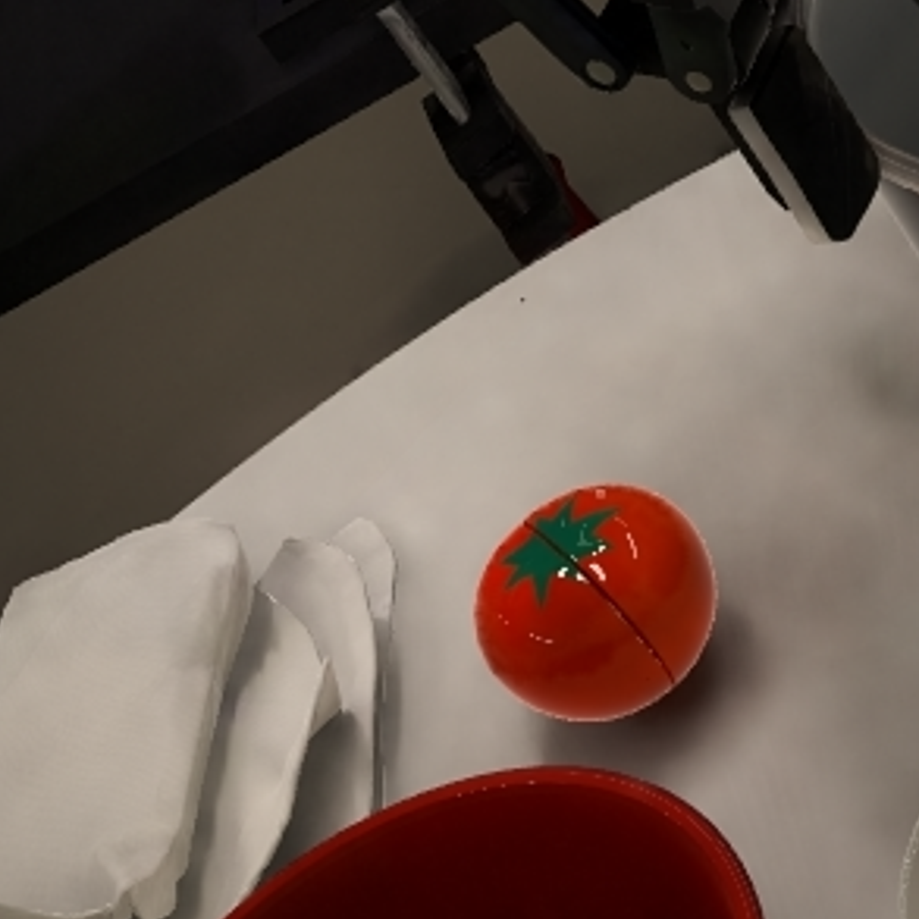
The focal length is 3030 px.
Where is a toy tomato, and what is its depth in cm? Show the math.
Pixel: (566, 622)
Endpoints: (508, 692), (686, 514)
Size in pixels = sqrt((686 - 508)^2 + (692 - 514)^2) = 252 px
Actual size: about 5.9 cm
Depth = focal length * actual size / size in pixels = 3030 * 5.9 / 252 = 70.9 cm
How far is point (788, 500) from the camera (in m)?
0.75
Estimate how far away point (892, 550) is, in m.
0.72
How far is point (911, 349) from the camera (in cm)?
77.4
